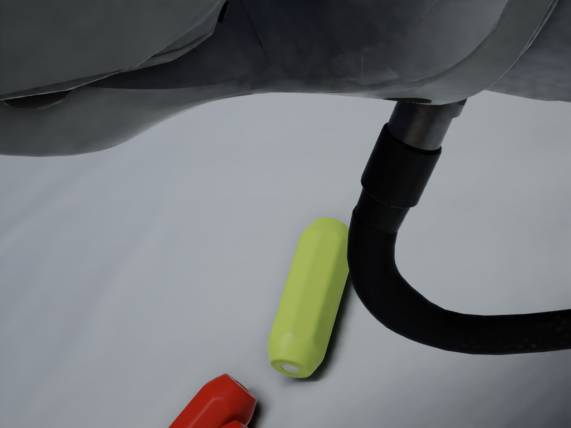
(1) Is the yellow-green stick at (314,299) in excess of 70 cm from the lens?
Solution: No.
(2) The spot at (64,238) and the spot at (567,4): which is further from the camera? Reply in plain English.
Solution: The spot at (64,238) is the farther one.
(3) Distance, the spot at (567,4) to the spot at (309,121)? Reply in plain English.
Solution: Close to 31.9 cm.
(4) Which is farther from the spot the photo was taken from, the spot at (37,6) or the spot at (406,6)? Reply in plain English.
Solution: My answer is the spot at (406,6).
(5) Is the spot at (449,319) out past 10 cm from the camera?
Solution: Yes.
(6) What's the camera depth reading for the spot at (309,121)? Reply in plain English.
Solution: It's about 50.6 cm away.
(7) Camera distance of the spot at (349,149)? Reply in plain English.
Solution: 48.2 cm from the camera.
